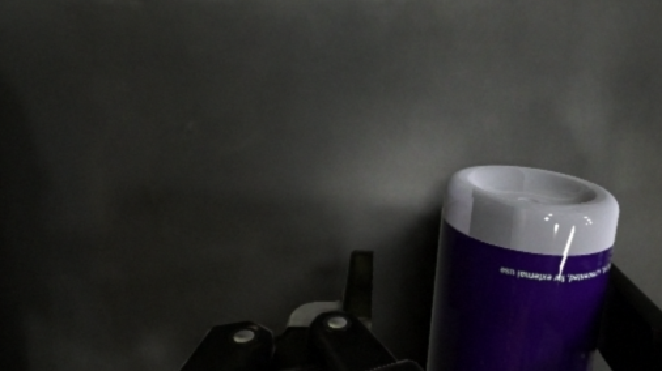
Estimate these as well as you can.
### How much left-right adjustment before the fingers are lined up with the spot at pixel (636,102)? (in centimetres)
right by 5.5cm

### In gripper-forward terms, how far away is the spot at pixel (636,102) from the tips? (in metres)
0.022m

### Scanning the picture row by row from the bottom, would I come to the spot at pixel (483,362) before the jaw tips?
yes

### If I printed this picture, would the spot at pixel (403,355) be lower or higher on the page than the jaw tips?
lower

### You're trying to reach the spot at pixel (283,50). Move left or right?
left

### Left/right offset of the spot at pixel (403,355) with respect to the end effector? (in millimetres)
left by 21mm

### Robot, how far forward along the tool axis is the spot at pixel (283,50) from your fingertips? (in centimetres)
0.5cm

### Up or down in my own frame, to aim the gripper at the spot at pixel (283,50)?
up

